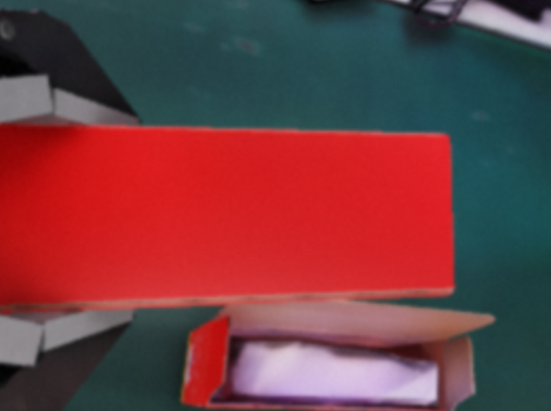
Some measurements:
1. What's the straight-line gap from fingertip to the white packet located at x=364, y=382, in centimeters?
22.3
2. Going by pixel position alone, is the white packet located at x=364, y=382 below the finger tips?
yes
